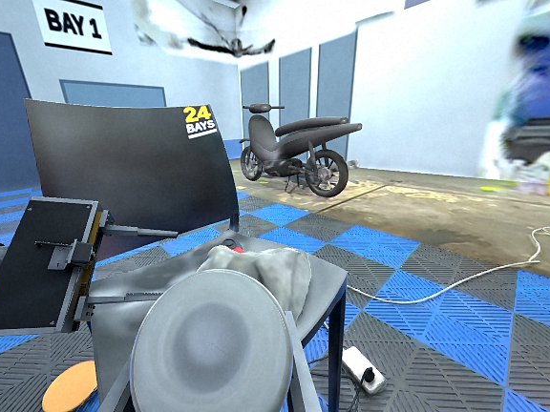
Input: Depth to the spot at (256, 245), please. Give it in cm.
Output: 58.8 cm or so.
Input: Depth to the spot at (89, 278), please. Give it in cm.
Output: 26.0 cm or so.
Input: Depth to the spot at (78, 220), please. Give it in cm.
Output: 26.6 cm or so.
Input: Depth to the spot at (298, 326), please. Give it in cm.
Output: 35.6 cm or so.
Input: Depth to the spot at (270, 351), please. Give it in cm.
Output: 7.9 cm or so.
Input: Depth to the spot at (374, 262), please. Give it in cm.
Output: 131.5 cm or so.
